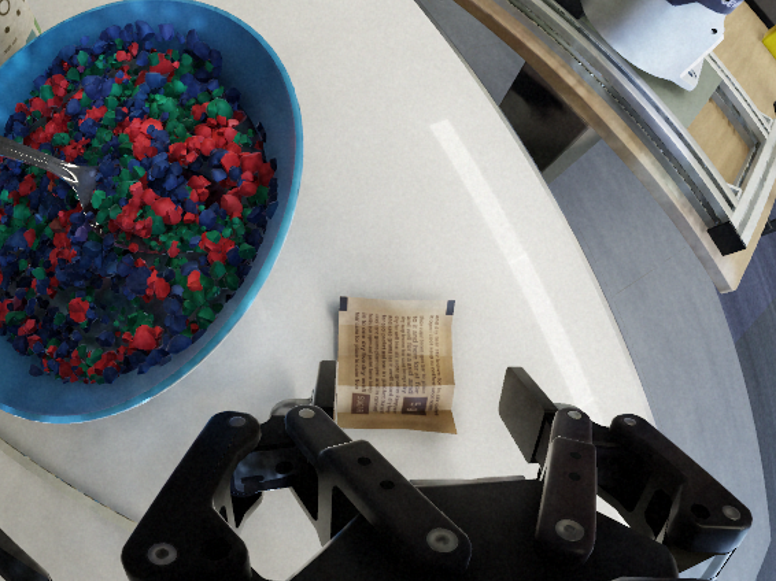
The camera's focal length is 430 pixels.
In the end effector's frame, the spot at <480, 232>'s up/down displacement from the approach line is 2 inches up.
For the jaws to point directly at the spot at <353, 328>, the camera frame direction is up.
To touch the spot at <647, 133>, the robot must shift its gripper 12 inches to the right, 6 inches up and 10 inches forward.
Laterally, the spot at <353, 328> lies away from the gripper tips by 1 inch to the left.
The brown packet is located 1 inch from the end effector's fingertips.
The forward offset of the spot at <353, 328> from the gripper's fingertips along the gripper's axis is 1 inch.
